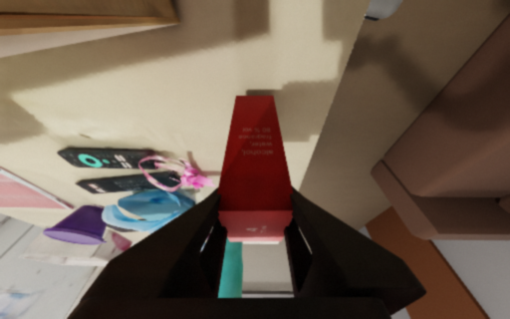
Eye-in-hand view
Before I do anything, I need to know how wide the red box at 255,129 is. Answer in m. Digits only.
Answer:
0.042
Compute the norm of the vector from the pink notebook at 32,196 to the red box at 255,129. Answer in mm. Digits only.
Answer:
643
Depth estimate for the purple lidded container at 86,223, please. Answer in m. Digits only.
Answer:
0.385
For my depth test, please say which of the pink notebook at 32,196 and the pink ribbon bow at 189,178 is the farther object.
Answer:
pink notebook
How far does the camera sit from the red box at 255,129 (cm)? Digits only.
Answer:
12.4
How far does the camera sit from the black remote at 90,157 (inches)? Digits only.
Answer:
10.0
